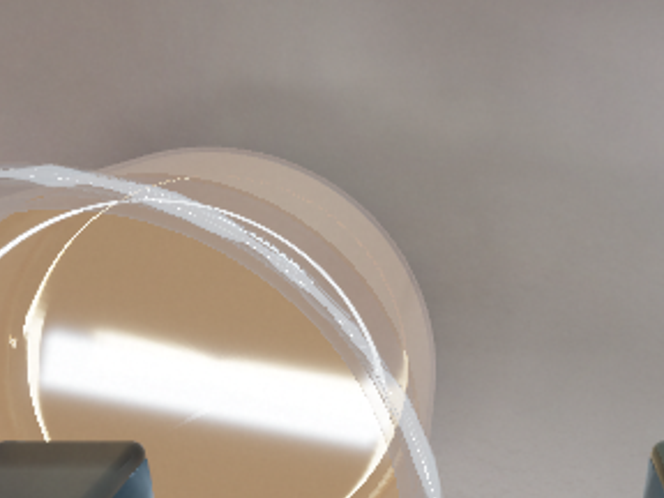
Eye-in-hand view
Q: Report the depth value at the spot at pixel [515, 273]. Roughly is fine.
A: 22 cm
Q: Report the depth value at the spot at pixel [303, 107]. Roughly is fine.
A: 22 cm
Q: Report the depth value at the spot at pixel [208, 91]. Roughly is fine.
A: 23 cm
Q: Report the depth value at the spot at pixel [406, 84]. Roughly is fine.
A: 22 cm
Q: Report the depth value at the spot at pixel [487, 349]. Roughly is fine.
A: 23 cm
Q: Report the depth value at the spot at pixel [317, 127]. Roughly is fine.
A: 22 cm
